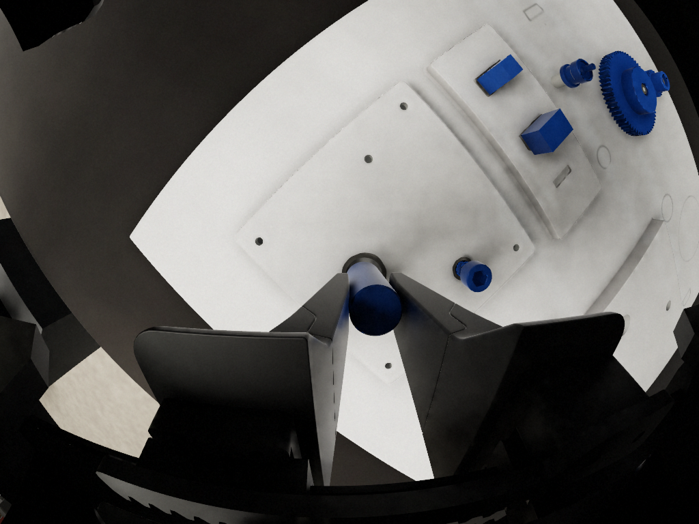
The blue small cylindrical fastener located at (479, 277) lies at a distance from the blue peg located at (384, 305) of about 63 millimeters.
In this image, the depth of the blue small cylindrical fastener located at (479, 277) is roughly 129 millimeters.
Relative to the camera, the blue block located at (508, 63) sits at a depth of 105 millimeters.
The camera is separated from the blue large disc located at (616, 84) by 120 millimeters.
The z-distance from the camera to the blue peg located at (384, 305) is 89 millimeters.
In terms of distance to the camera, between the point at (151, 164) and the point at (143, 436) the larger belongs to the point at (143, 436).
Measured from the camera, the blue small stepped cylinder located at (578, 70) is 104 millimeters away.
Of the two, the point at (182, 124) and the point at (602, 275), the one nearest the camera is the point at (182, 124).
